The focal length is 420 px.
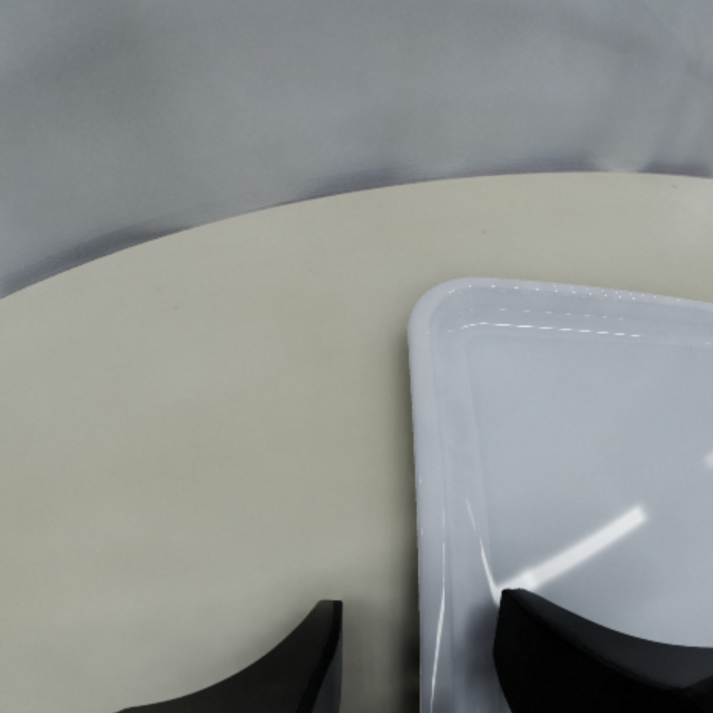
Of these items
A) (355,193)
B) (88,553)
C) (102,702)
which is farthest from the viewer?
(355,193)

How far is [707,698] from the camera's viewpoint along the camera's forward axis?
23 millimetres

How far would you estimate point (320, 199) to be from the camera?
0.225 meters

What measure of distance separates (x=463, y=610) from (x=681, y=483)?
94mm

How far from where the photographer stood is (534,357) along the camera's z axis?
149 mm

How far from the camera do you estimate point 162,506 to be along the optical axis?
11.6cm

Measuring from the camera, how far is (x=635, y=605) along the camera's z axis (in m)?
0.089

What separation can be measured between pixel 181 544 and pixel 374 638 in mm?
62

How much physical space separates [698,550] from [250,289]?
20.4 centimetres

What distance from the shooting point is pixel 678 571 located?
0.093 m

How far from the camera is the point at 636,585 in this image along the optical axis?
93mm

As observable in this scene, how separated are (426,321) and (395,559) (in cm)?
8.0

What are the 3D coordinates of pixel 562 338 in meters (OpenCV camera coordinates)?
(0.084, -0.008, 0.155)

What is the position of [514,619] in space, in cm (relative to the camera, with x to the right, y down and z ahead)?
(3.5, 5.8, 7.5)

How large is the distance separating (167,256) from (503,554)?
19.9 centimetres

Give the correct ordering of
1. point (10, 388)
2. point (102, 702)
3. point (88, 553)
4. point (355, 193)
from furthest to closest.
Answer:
point (355, 193) → point (10, 388) → point (88, 553) → point (102, 702)

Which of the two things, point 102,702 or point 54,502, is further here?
point 54,502

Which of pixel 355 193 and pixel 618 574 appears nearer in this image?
pixel 618 574

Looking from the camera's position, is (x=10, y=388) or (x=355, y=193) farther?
(x=355, y=193)

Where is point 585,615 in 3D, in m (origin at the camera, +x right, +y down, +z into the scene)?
(0.065, 0.073, 0.090)

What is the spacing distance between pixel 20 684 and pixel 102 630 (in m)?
0.043

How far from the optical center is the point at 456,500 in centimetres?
11.1

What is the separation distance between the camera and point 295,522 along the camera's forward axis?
0.114 metres
